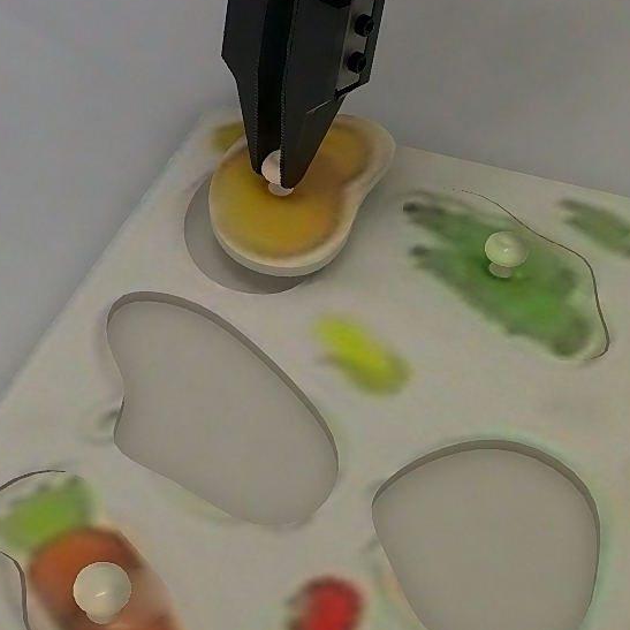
Estimate the distance between the camera and the spot at pixel column 305, row 415.
Answer: Depth: 31.2cm.
What is the Euclidean distance between the spot at pixel column 315, row 478 and the spot at pixel column 544, row 333?
Answer: That's roughly 7.9cm.
Give me the range from the camera to the spot at pixel column 544, row 333.
Answer: 33.6cm from the camera.
Give the depth of the spot at pixel column 315, row 478 relative to the camera.
Answer: I'd estimate 29.7cm.
The spot at pixel column 540, row 366 — depth?
Answer: It's 32.6cm away.
Could you tell me how far apart the spot at pixel column 358, row 194 and the spot at pixel column 450, row 325 really are?
Answer: Somewhere around 4.9cm.
What depth does the camera see the spot at pixel column 450, row 325 at?
Answer: 33.5cm or so.
What's the distance from my viewpoint to the spot at pixel column 488, row 396?
Answer: That's 31.7cm.
